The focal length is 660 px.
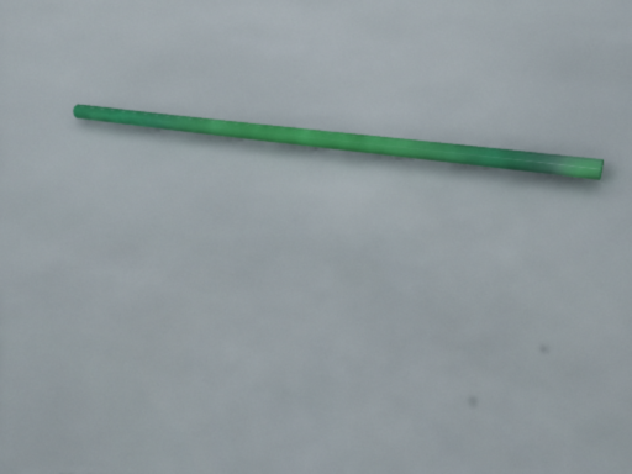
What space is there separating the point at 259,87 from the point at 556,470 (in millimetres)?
226

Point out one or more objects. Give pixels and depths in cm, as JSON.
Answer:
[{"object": "green stick", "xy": [321, 141], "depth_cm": 28.0}]

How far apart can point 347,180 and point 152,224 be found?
0.086 meters

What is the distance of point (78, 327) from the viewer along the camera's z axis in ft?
0.827

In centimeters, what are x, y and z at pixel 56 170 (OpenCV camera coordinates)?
(-12.8, -3.3, 32.4)

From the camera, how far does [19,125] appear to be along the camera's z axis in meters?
0.361

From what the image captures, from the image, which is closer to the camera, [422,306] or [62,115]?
[422,306]

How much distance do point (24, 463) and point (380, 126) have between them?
189 mm

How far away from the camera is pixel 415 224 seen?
0.803ft

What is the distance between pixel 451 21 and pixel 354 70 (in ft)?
0.182

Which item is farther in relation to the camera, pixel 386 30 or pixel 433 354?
pixel 386 30

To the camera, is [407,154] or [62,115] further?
[62,115]

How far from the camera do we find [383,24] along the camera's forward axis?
339 mm

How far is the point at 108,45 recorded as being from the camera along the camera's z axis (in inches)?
15.66

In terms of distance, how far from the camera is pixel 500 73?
0.952ft

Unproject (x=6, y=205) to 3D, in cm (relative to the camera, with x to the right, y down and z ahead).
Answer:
(-14.9, -1.5, 31.5)

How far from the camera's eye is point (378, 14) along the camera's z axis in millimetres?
346

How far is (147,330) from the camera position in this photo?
0.243 meters
